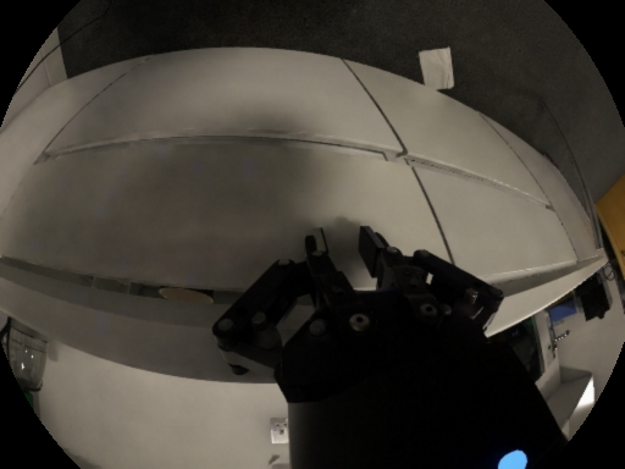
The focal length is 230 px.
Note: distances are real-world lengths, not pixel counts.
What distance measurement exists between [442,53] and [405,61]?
16.8 centimetres

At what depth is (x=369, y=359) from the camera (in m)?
0.06

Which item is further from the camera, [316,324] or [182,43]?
[182,43]

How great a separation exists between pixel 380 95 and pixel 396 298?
1.492 feet

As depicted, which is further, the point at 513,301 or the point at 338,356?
the point at 513,301

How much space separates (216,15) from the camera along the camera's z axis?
0.46 meters

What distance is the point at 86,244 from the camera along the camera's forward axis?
0.13 metres

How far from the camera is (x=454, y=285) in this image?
0.10 meters

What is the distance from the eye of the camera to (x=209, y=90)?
29.3 cm

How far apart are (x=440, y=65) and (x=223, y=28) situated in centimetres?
82.7

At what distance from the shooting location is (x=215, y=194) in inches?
7.21

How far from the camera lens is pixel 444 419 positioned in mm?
25

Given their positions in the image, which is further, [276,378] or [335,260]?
[335,260]

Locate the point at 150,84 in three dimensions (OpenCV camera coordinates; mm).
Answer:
(-317, -293, 296)

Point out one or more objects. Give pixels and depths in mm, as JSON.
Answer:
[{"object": "white paper towel", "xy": [433, 71], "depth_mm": 666}, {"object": "drawer", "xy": [494, 235], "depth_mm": 238}, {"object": "base door", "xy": [180, 99], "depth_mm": 269}]

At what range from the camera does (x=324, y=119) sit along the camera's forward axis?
28.8cm

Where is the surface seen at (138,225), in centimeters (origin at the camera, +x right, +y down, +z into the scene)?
(-14.6, -0.8, 15.2)

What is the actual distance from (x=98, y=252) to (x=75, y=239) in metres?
0.04
